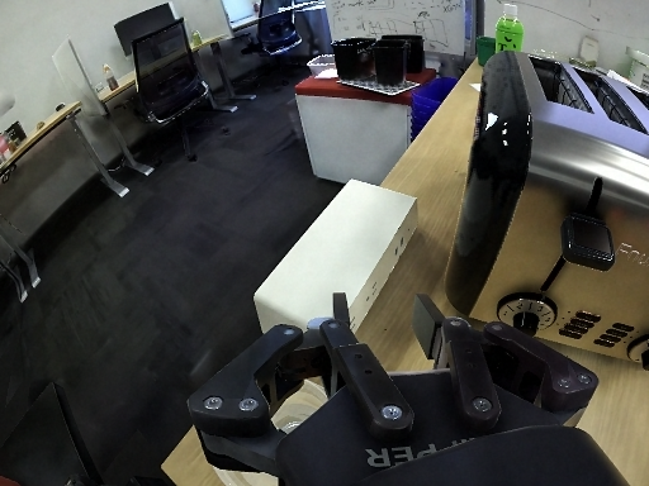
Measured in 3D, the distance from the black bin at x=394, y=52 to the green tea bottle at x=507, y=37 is 53.8cm.
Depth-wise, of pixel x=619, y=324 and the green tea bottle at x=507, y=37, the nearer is pixel x=619, y=324.
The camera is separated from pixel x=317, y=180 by 166.4cm.
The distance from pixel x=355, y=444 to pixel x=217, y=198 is 180.6cm.
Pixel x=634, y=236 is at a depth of 11.0cm.
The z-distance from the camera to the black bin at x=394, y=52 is 93.4cm.
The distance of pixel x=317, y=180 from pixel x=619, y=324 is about 159.0cm.
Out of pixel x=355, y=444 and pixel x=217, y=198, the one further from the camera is pixel x=217, y=198.
